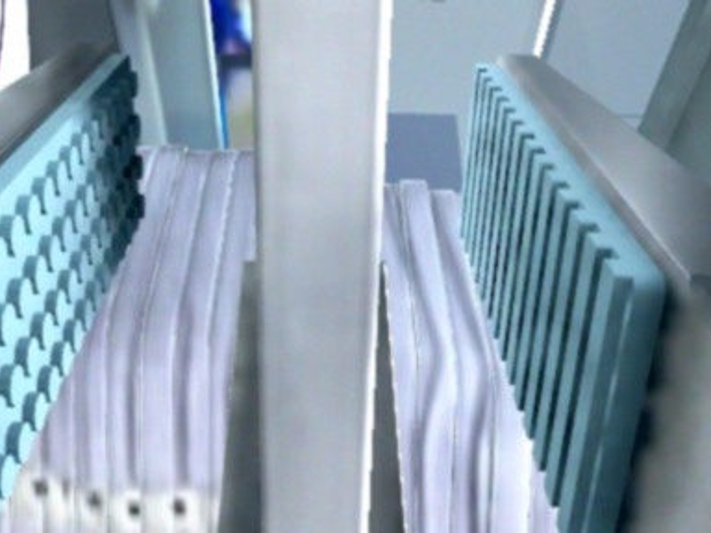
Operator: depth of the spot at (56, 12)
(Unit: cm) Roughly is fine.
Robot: 54
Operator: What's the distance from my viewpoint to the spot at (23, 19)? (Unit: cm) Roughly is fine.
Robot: 44
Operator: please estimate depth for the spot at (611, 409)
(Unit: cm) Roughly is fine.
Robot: 6
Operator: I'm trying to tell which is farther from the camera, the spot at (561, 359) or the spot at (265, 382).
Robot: spot at (265, 382)
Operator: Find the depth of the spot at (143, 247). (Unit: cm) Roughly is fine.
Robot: 38
